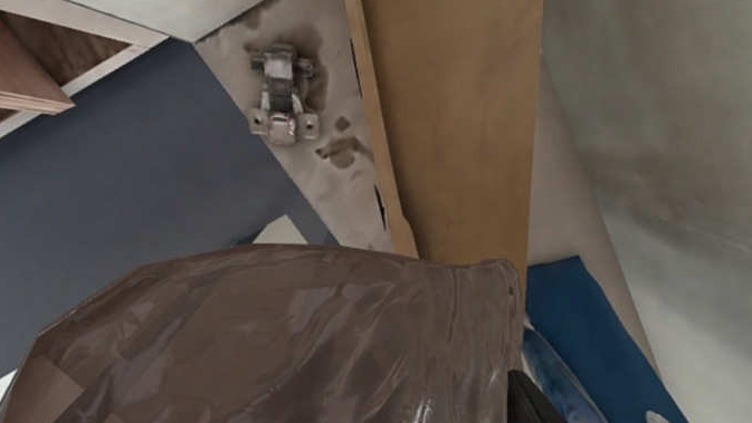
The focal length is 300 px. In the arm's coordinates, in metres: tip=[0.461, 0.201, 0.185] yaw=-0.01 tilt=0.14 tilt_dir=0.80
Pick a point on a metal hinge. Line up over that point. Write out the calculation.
Metal hinge: at (295, 126)
Going straight down, the gripper lands at: (379, 182)
Offset right in the image ≈ -0.077 m
Offset up in the image ≈ 0.054 m
Image right, in the arm's axes = (cos(yaw), sin(yaw)) = (cos(-0.01), sin(-0.01)) = (1.000, -0.010)
Image up, in the arm's axes = (-sin(yaw), cos(yaw)) = (0.010, 1.000)
Move = offset right × image right + offset up × image up = -0.077 × (1.000, -0.010) + 0.054 × (0.010, 1.000) = (-0.076, 0.055) m
New position = tip + move = (0.461, 0.201) + (-0.076, 0.055) = (0.385, 0.256) m
Distance to move = √((-0.076)² + 0.055²) = 0.094 m
Already lined up (within 0.02 m)? 0.094 ≥ 0.02, so no
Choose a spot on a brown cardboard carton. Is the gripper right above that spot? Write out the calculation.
Brown cardboard carton: at (448, 132)
Going straight down, the gripper lands at: (379, 182)
Offset right in the image ≈ 0.031 m
Offset up in the image ≈ 0.065 m
Image right, in the arm's axes = (cos(yaw), sin(yaw)) = (cos(-0.01), sin(-0.01)) = (1.000, -0.010)
Image up, in the arm's axes = (-sin(yaw), cos(yaw)) = (0.010, 1.000)
Move = offset right × image right + offset up × image up = 0.031 × (1.000, -0.010) + 0.065 × (0.010, 1.000) = (0.032, 0.065) m
New position = tip + move = (0.461, 0.201) + (0.032, 0.065) = (0.493, 0.266) m
Distance to move = √(0.032² + 0.065²) = 0.072 m
Lined up (within 0.02 m)? 0.072 ≥ 0.02, so no
